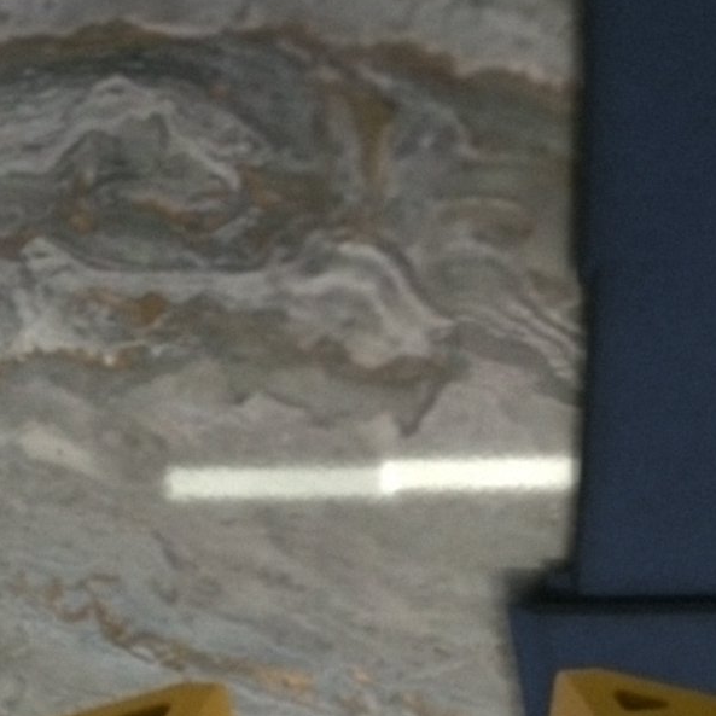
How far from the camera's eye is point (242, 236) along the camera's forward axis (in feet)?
0.431

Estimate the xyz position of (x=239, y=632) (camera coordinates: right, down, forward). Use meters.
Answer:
(-0.026, 0.059, 0.163)

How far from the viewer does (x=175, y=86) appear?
122 millimetres

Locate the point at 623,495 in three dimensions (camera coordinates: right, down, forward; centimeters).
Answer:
(5.0, 2.5, 14.2)

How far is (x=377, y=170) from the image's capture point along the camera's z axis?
0.127m

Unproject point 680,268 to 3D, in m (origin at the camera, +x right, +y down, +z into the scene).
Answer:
(0.054, -0.016, 0.126)

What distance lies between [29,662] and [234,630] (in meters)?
0.055

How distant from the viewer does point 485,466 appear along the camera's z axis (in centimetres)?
14.6

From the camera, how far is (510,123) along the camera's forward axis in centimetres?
12.3

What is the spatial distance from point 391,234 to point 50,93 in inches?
2.47

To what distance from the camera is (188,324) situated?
0.137 meters

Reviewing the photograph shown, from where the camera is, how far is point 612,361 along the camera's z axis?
5.21 inches

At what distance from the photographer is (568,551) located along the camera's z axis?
153 millimetres

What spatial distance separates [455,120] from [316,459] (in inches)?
2.59

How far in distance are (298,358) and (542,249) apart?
1.81 inches

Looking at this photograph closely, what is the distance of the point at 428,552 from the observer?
154mm
